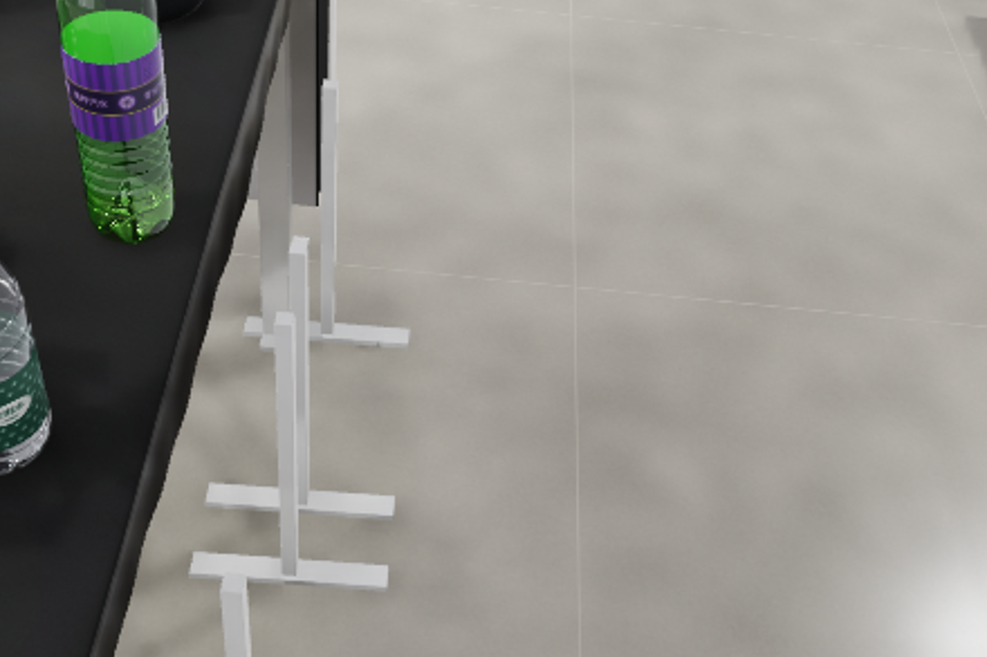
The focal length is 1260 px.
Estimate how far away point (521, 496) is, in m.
1.66
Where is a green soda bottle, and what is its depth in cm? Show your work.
Location: (124, 63)
Edges: (67, 94), (165, 83)
Apparent size = sqrt((165 - 67)^2 + (94 - 83)^2) = 99 px
Actual size ≈ 6.1 cm
Distance from the camera = focal length * actual size / apparent size = 1260 * 6.1 / 99 = 77.6 cm
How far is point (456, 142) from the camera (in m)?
2.23
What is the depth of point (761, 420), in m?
1.80
